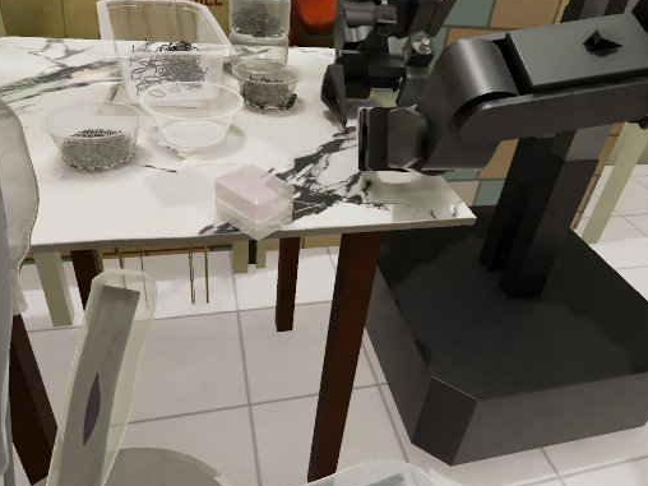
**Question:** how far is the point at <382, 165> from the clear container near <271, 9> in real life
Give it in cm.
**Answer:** About 36.9 cm.

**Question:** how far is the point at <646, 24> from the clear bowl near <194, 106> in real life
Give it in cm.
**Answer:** About 50.1 cm.

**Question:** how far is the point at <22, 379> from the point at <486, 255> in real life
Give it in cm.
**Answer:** About 95.3 cm.

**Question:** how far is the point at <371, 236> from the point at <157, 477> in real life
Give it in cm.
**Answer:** About 39.6 cm.

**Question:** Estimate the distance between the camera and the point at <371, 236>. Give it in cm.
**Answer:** About 62.0 cm.

